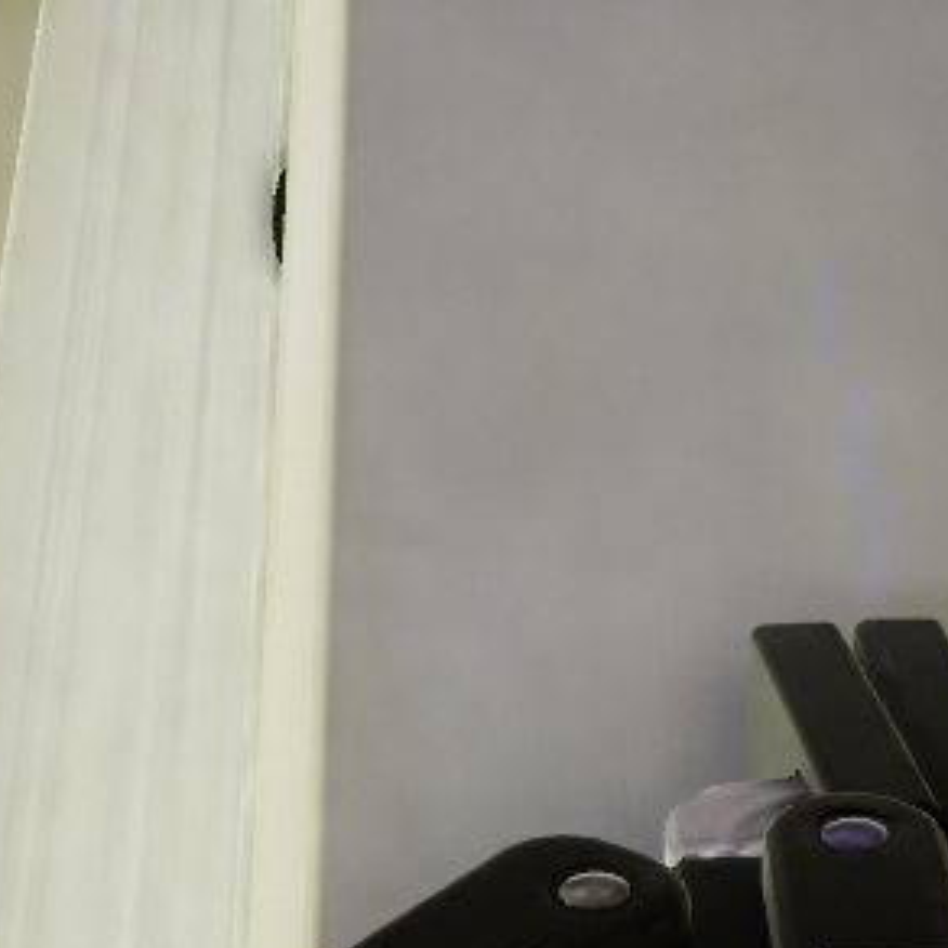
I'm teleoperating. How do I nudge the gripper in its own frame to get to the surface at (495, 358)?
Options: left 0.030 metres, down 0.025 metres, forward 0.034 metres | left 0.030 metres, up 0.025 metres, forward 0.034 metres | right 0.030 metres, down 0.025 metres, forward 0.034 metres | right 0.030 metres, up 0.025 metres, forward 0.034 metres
left 0.030 metres, up 0.025 metres, forward 0.034 metres
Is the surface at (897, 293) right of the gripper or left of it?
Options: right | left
right
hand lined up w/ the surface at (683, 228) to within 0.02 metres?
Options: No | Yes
No
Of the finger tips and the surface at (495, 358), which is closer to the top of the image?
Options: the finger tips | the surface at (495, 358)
the surface at (495, 358)
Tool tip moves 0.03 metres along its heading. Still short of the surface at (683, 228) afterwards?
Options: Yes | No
Yes
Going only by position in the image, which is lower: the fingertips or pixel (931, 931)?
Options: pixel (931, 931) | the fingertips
pixel (931, 931)
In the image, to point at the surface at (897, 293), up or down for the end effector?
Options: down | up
up
